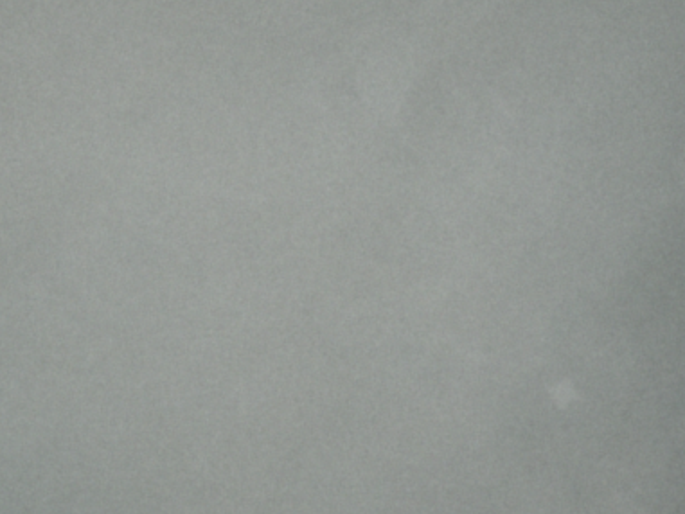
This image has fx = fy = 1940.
| spatial distance the point at x=601, y=141 to the point at x=356, y=464 (centimeters) | 8.6 |
| distance camera to the point at x=356, y=464 (centimeters) | 41.4 |
| the point at x=322, y=164 ↔ the point at x=473, y=241 distance (centimeters) | 4.1 |
| measured depth of the point at x=322, y=164 (centimeters) | 38.2 |
